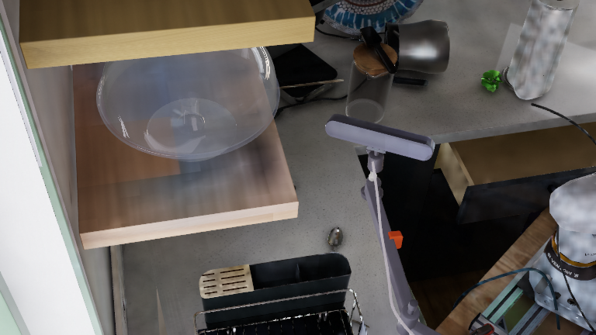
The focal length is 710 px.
The black utensil near (368, 32) is how far from the clear round vessel near (102, 110)? Answer: The clear round vessel near (102, 110) and the black utensil near (368, 32) are 3.1 feet apart.
The steel pitcher near (412, 47) is how far from pixel (225, 168)? Answer: Pixel (225, 168) and the steel pitcher near (412, 47) are 3.4 feet apart.
The glass pitcher near (373, 103) is how far from the dish rack near (284, 322)? Answer: The dish rack near (284, 322) and the glass pitcher near (373, 103) are 2.2 feet apart.
The black power cord near (281, 108) is how far from pixel (71, 285)? Answer: Pixel (71, 285) and the black power cord near (281, 108) are 3.4 feet apart.
Pixel (446, 57) is how far from the white paper towel roll near (526, 82)? Answer: The white paper towel roll near (526, 82) and pixel (446, 57) are 0.8 feet apart.
Pixel (377, 60) is how far from pixel (487, 130)? Answer: Pixel (487, 130) and pixel (377, 60) are 1.3 feet apart.
Depth estimate for the glass pitcher near (373, 103), please. Answer: The camera sees the glass pitcher near (373, 103) at a depth of 6.1 feet.
